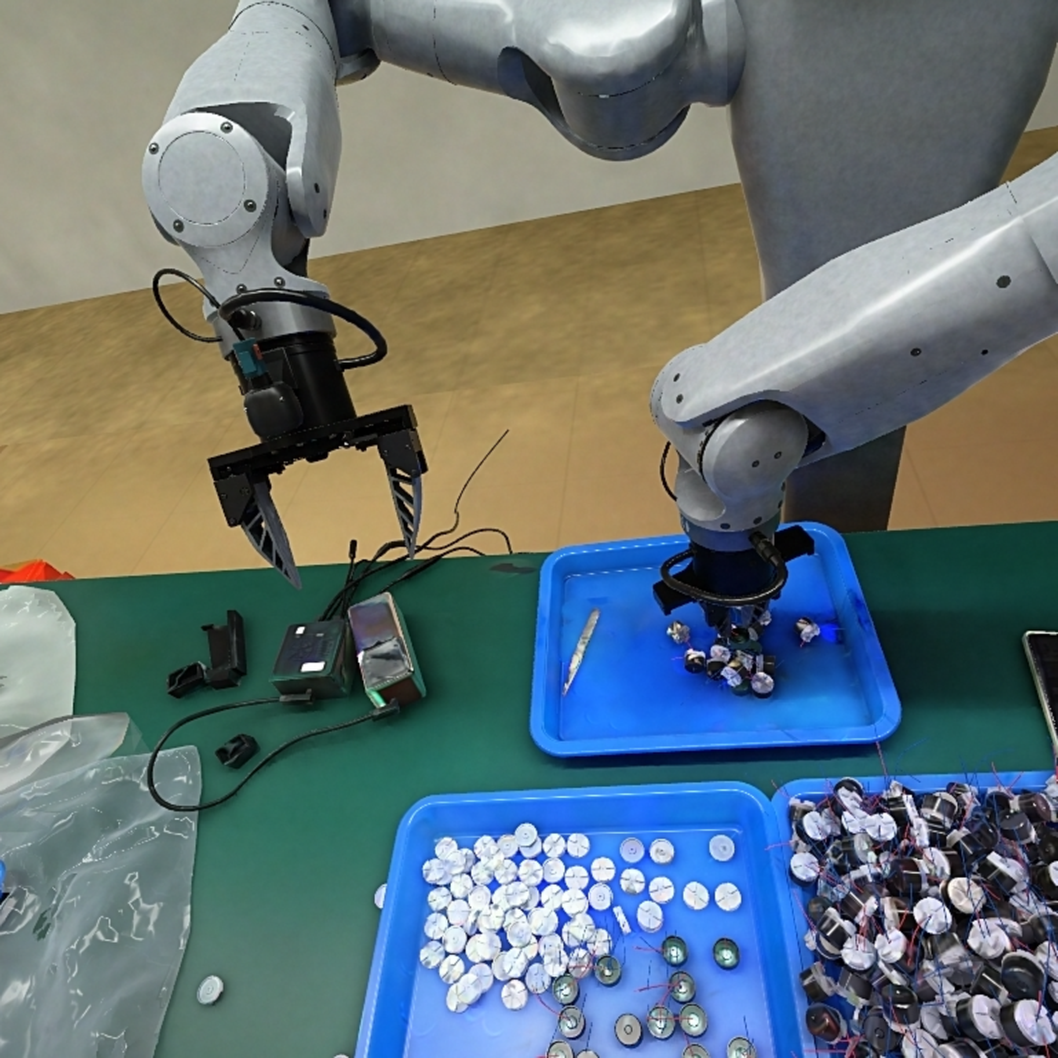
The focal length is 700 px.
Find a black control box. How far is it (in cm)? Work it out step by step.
Position in the image: (321, 674)
Opposite edges: (305, 622), (318, 699)
Apparent size = √((318 − 305)² + (699 − 622)²) = 78 px
Real size ≈ 9.0 cm
Depth = focal length × real size / apparent size = 700 × 9.0 / 78 = 80.8 cm
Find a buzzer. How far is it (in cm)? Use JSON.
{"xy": [1022, 1024], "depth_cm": 36.7}
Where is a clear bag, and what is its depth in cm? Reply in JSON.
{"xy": [42, 754], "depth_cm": 50.6}
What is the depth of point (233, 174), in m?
0.411
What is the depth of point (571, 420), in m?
2.322
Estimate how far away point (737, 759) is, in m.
0.636
